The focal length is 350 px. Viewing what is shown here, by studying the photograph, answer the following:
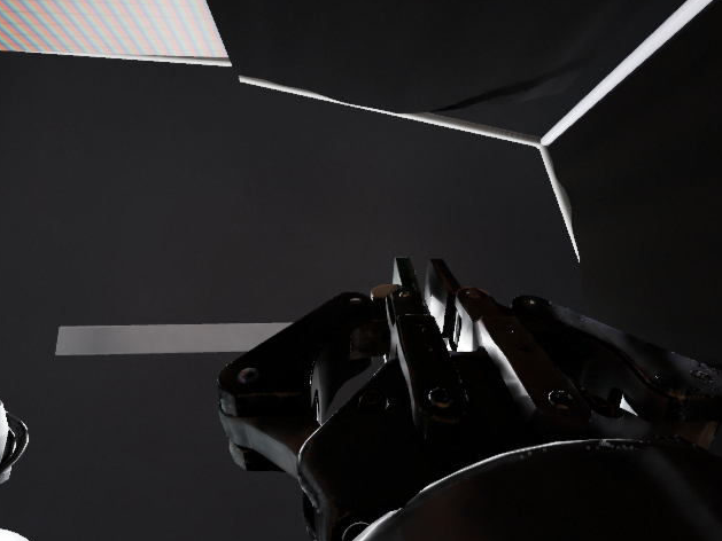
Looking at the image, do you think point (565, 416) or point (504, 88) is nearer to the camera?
point (565, 416)

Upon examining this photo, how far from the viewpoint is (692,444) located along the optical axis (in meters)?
0.075

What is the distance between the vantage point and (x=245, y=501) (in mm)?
1687

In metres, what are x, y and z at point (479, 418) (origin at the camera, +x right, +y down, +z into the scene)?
(0.026, 0.033, 0.080)

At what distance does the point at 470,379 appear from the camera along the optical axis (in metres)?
0.091

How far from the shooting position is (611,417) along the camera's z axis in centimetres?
8.6

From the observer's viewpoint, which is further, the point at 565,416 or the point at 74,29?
the point at 74,29

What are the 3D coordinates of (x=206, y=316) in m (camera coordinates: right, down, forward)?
(-0.802, 0.234, 1.807)

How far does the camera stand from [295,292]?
1.858 meters

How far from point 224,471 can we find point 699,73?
6.907ft

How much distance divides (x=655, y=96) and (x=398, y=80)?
534 mm

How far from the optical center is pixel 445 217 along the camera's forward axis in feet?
6.513

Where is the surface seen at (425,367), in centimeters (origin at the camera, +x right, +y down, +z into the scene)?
(1.5, 2.3, 8.4)

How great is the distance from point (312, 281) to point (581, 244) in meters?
1.266

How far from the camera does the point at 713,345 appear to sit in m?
0.668

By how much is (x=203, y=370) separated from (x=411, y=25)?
171.1 centimetres

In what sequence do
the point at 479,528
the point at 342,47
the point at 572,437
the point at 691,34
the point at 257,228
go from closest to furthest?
the point at 479,528 → the point at 572,437 → the point at 691,34 → the point at 342,47 → the point at 257,228

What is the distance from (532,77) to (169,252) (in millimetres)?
1787

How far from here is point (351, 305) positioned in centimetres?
11.9

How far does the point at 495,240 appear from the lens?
1.984 m

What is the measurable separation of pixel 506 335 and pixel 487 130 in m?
1.062

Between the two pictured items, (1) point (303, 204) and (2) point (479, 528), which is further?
(1) point (303, 204)

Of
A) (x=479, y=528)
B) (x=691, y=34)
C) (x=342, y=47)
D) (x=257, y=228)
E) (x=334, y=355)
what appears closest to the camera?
(x=479, y=528)
